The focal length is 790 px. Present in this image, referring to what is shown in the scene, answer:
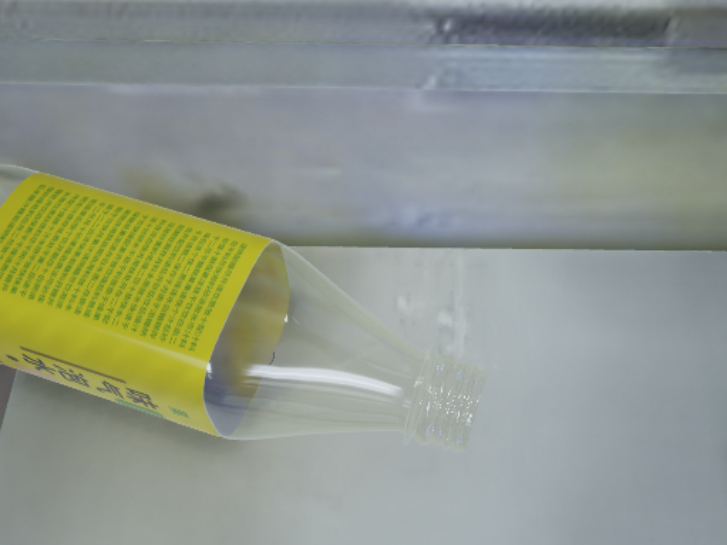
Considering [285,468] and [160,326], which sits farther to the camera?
[285,468]

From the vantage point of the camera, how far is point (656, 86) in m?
0.234

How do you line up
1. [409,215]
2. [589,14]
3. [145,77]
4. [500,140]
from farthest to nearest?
1. [409,215]
2. [500,140]
3. [145,77]
4. [589,14]

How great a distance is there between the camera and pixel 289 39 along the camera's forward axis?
0.226 m

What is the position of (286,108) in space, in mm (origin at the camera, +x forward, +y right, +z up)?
(254, -25, 53)

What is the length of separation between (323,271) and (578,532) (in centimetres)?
12.5

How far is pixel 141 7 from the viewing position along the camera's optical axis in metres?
0.223

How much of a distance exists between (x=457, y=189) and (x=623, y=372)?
0.088m

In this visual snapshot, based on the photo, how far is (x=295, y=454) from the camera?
0.852 feet

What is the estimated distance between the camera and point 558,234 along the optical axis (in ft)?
1.030

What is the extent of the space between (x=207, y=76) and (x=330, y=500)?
13.7cm

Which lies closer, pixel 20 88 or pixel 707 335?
pixel 20 88

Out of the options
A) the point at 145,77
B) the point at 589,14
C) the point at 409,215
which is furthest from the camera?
the point at 409,215

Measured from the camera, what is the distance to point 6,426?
269 mm

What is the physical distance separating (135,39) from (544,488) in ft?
0.608

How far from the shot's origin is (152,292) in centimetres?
22.5

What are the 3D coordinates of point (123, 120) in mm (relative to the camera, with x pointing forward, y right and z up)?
(263, -79, 50)

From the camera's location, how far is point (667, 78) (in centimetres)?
23.2

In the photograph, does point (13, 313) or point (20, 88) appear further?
point (20, 88)

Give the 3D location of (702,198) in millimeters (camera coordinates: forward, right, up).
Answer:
(288, 127, 28)

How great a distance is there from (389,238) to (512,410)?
0.093m

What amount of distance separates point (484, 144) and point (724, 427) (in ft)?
0.406

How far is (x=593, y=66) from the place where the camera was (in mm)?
228
